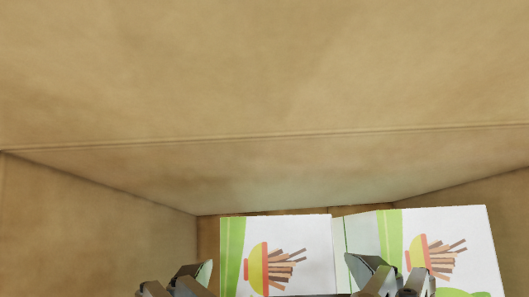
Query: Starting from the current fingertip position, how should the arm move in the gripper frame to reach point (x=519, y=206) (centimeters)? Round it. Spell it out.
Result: Eighteen centimetres to the right, three centimetres up and two centimetres forward
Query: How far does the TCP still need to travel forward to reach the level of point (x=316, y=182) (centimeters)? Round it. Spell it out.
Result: Three centimetres
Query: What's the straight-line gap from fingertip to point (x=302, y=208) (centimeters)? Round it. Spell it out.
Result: Twenty-six centimetres
